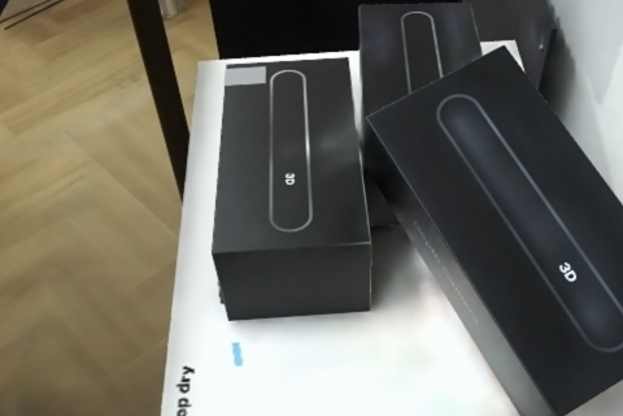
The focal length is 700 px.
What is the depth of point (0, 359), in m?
1.104
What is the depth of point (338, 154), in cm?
49.7
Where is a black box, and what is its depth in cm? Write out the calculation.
Pixel: (305, 180)
Edge pixels: (217, 193), (364, 184)
Size in the image = sqrt((364 - 217)^2 + (193 - 184)^2) = 147 px
Actual size ≈ 10.0 cm
Depth = focal length * actual size / size in the image = 700 * 10.0 / 147 = 47.6 cm
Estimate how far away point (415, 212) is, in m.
0.423
